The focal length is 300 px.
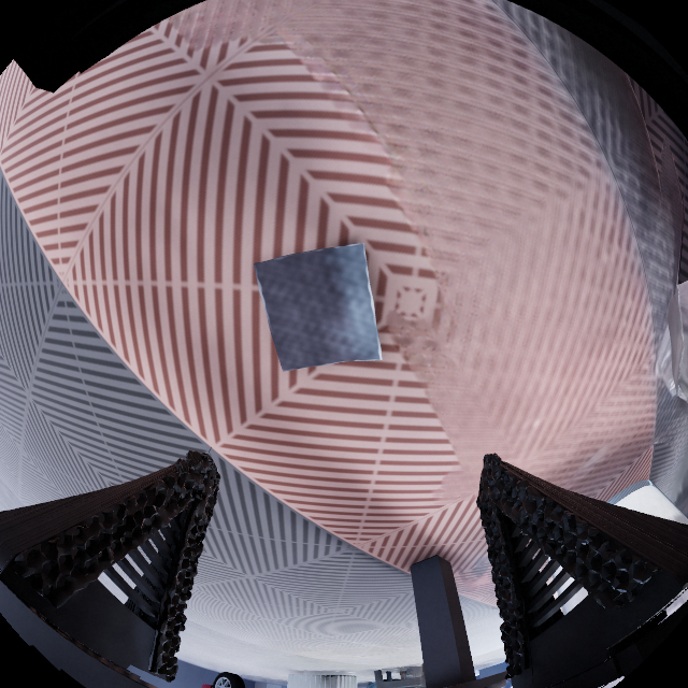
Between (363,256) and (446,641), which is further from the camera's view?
(446,641)

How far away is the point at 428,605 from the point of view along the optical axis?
25.1 cm

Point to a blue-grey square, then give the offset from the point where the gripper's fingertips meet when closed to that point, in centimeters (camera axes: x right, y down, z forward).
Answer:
[334,320], offset (-0.6, -5.8, 9.6)

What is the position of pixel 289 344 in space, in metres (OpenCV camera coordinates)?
(-0.036, 0.000, 0.195)

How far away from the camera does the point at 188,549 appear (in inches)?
2.69

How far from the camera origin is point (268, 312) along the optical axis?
186 millimetres

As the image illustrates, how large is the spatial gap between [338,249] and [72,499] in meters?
0.166

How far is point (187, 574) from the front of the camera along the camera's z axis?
65 mm

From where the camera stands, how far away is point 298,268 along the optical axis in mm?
175

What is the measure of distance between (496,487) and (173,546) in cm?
10.0

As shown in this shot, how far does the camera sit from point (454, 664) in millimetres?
167

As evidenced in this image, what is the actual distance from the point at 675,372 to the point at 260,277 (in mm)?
472

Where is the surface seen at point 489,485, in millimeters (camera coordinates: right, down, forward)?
(46, 45, 80)

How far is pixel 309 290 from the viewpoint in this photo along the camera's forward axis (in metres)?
0.181

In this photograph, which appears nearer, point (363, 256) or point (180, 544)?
point (180, 544)

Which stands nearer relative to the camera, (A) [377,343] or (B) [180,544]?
(B) [180,544]

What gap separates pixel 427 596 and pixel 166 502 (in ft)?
1.184

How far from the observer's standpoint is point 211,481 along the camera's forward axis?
0.292ft
